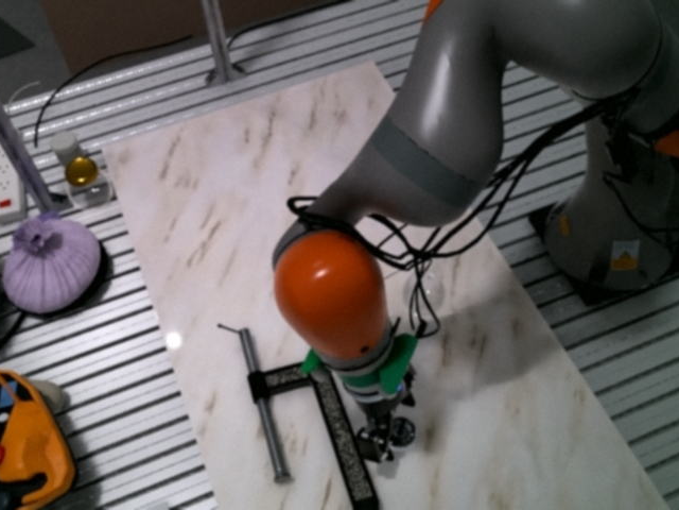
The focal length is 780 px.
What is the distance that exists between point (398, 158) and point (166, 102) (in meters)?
0.97

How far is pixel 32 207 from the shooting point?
151.7cm

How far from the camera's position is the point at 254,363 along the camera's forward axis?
4.111 ft

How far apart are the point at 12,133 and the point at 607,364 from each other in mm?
1057

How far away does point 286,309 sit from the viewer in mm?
878

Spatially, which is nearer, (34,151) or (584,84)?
(584,84)

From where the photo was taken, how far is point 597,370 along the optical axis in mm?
1256

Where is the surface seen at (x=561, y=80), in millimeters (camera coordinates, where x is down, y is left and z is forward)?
(-171, -218, 764)

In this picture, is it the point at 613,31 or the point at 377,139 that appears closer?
the point at 613,31

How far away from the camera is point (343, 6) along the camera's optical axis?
180.3 centimetres

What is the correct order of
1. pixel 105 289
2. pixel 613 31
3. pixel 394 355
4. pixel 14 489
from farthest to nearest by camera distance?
pixel 105 289 > pixel 14 489 > pixel 394 355 > pixel 613 31

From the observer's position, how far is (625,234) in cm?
125.4

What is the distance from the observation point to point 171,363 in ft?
4.26

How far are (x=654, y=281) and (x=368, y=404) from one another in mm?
582

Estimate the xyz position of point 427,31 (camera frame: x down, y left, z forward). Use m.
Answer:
(-0.232, -0.091, 0.810)

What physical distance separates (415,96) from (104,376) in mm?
768

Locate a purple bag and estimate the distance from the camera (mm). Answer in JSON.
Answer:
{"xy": [39, 245], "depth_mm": 1300}

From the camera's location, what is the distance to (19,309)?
1.35 meters

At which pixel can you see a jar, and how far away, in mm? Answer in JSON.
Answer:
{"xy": [102, 194], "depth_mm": 1458}
